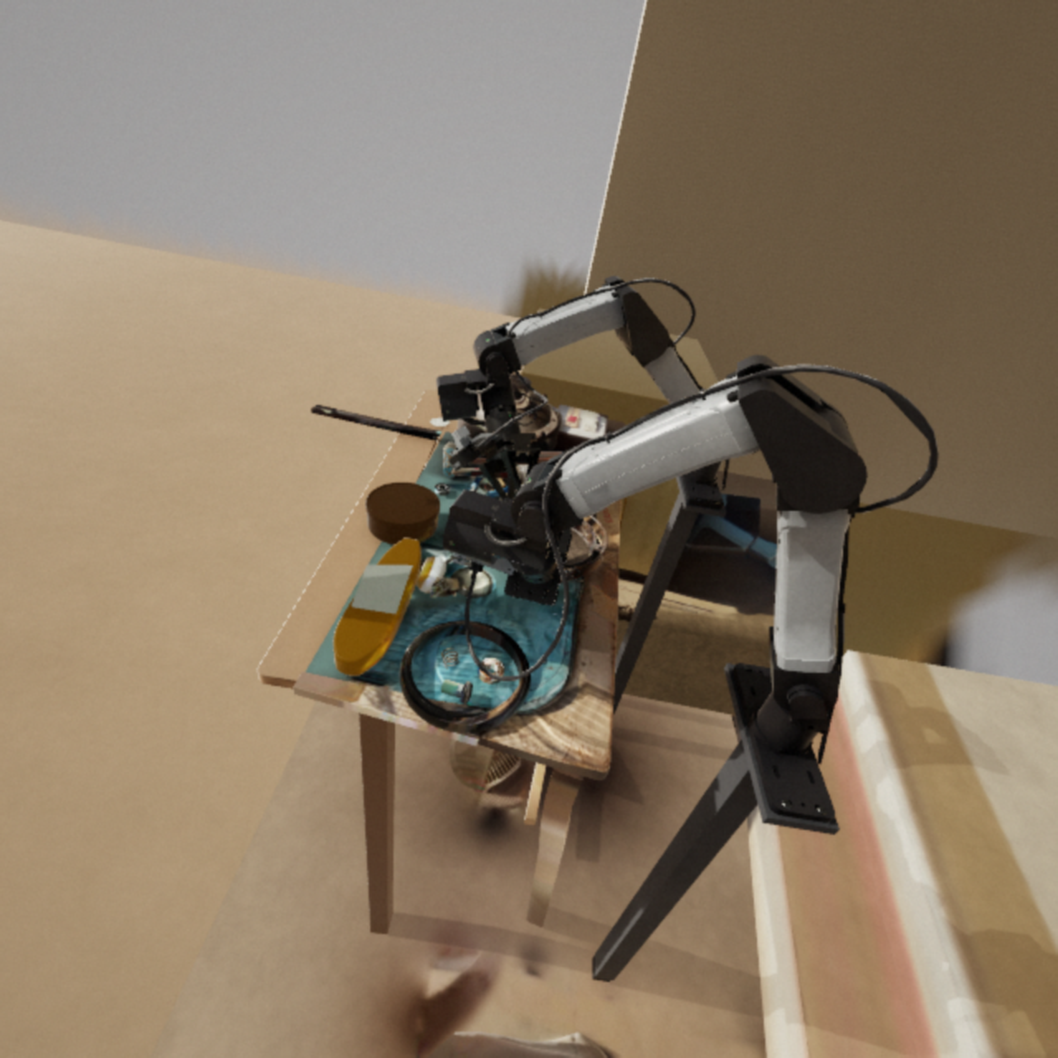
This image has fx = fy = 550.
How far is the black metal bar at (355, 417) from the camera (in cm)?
115.0
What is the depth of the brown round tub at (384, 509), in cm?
82.1
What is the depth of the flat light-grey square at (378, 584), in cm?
75.5
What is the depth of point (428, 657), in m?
0.71
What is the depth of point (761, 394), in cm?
41.7
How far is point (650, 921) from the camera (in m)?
0.99
